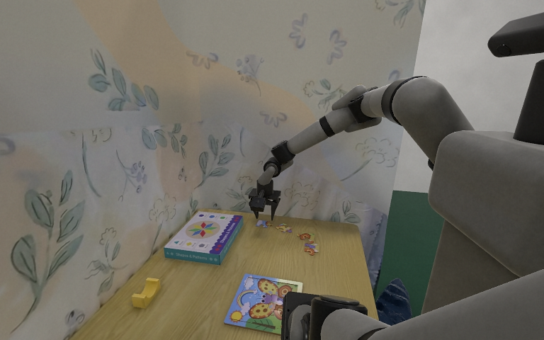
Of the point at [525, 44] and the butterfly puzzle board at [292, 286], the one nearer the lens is the point at [525, 44].
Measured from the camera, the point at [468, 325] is 73 mm away.
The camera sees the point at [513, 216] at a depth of 268 mm.
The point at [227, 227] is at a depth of 835 mm.
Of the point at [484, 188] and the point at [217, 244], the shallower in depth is the point at [484, 188].
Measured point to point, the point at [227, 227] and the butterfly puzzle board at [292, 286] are 290 mm apart.
